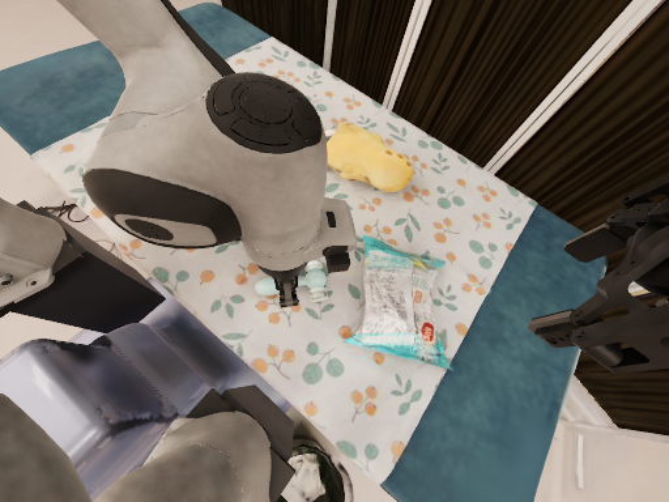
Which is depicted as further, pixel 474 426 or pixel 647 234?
pixel 474 426

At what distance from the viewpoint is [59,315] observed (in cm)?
52.5

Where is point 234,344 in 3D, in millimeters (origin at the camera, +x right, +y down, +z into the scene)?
(-168, 157, 448)

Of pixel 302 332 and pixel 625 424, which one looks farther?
pixel 625 424

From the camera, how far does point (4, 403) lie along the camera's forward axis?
12.2cm

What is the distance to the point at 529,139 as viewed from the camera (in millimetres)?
803

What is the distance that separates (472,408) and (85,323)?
80.6cm

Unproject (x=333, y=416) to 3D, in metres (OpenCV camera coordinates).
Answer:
(-0.001, 0.261, 0.423)

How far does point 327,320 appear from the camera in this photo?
19.08 inches

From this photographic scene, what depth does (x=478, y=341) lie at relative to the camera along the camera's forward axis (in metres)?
0.505

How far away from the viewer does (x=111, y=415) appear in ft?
1.266

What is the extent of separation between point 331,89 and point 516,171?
2.139 ft

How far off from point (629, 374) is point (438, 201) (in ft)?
3.001

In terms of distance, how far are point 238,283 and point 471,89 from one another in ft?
3.074

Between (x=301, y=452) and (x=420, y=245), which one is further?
(x=301, y=452)

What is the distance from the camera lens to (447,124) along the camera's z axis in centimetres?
100.2

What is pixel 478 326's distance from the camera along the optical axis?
0.518 meters

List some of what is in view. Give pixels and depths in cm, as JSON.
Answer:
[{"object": "yellow-orange plush toy", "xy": [356, 147], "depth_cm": 58.1}]
